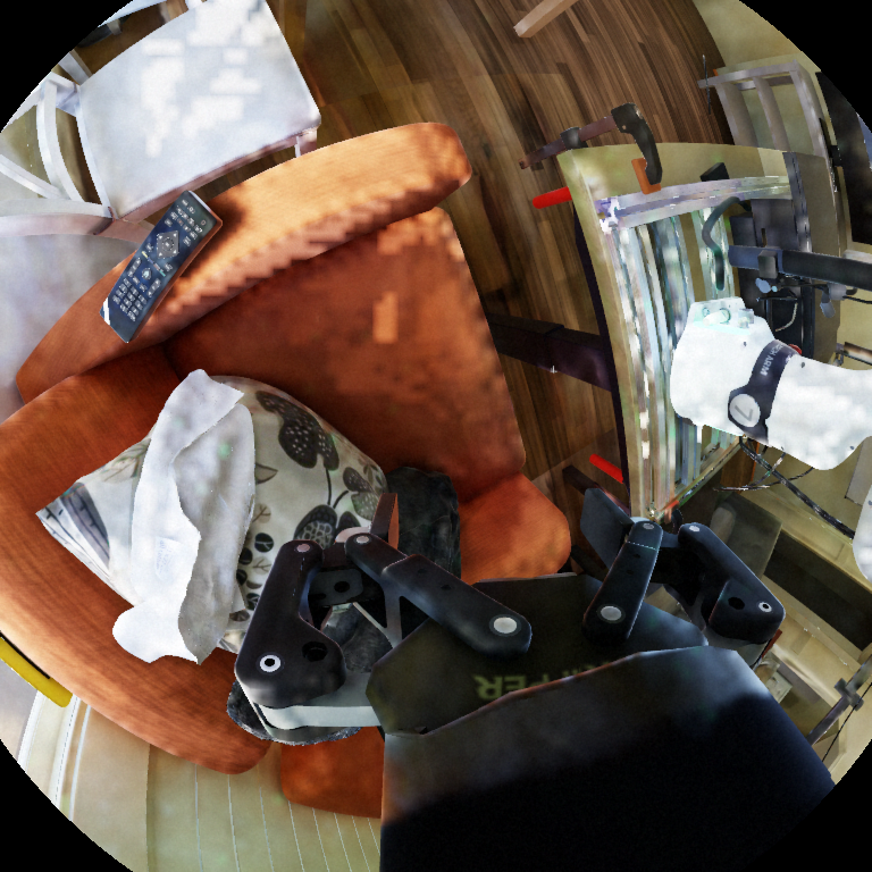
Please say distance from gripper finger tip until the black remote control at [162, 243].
Around 365 mm.
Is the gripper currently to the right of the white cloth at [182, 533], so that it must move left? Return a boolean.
True
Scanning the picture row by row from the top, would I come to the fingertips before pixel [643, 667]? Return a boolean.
True.
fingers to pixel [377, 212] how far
Around 389 mm.
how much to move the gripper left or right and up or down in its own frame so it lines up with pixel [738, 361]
Right by 314 mm and up by 75 mm.
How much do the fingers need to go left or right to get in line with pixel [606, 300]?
Right by 194 mm.
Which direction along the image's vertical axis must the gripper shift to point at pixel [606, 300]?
Up.
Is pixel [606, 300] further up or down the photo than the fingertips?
Up.
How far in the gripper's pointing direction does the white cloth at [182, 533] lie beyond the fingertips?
Around 54 mm.
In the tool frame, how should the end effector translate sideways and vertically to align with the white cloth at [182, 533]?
Left by 224 mm and down by 61 mm.
